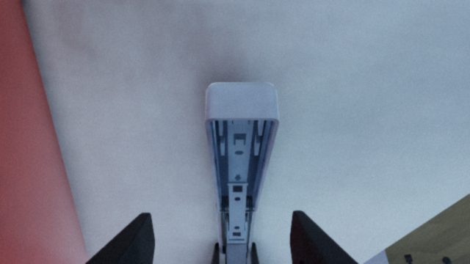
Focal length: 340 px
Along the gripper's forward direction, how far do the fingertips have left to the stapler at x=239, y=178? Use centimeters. 5.3
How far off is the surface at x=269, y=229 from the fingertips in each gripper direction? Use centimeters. right by 3.4, down by 11.5, forward by 11.2
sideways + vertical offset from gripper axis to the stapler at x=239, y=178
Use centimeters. right by 0.7, down by 2.1
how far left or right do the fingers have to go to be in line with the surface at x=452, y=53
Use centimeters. right by 9.2
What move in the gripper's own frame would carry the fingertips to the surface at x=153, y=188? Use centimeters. left by 4.6, down by 5.6, forward by 9.0
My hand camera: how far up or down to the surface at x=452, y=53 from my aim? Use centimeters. up by 4.2
